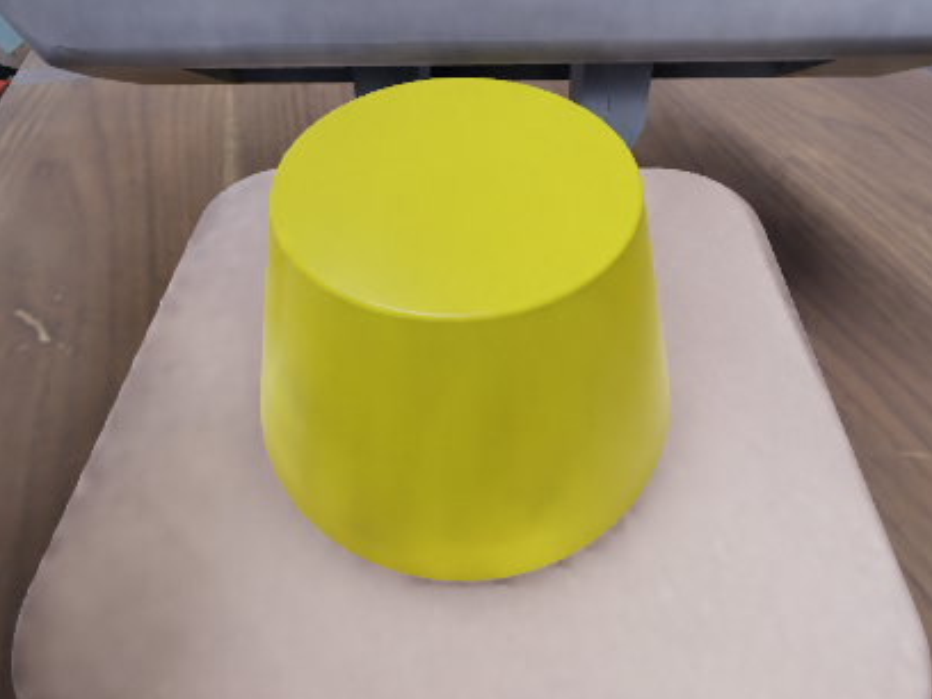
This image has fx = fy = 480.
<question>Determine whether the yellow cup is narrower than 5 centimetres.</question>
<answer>yes</answer>
